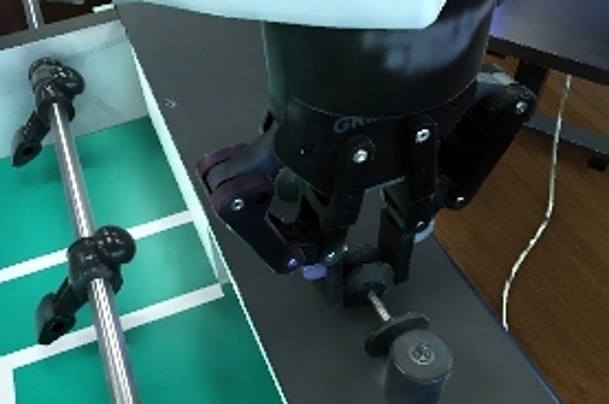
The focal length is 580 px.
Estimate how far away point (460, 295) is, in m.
0.305
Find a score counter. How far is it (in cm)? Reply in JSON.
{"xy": [410, 391], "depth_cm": 25.0}
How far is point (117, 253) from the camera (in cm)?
37.0
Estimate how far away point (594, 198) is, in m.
1.468
